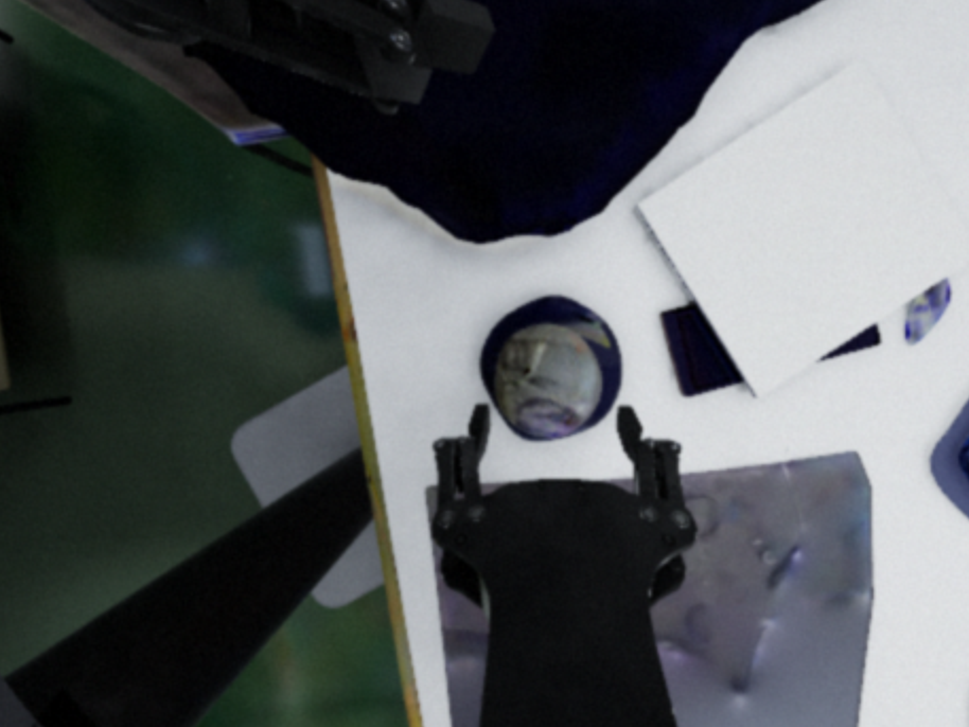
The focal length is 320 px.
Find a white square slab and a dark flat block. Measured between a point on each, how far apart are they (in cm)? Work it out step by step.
White square slab: at (838, 198), depth ≈ 25.0 cm
Dark flat block: at (692, 352), depth ≈ 25.6 cm
Offset across the image ≈ 16.3 cm
Depth offset = 25.6 - 25.0 = 0.6 cm
Straight-line distance = sqrt(offset across the image^2 + depth offset^2) = sqrt(16.3^2 + 0.6^2) = 16.3 cm
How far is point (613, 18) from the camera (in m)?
0.197
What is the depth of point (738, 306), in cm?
25.0
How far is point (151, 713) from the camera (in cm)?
23.9
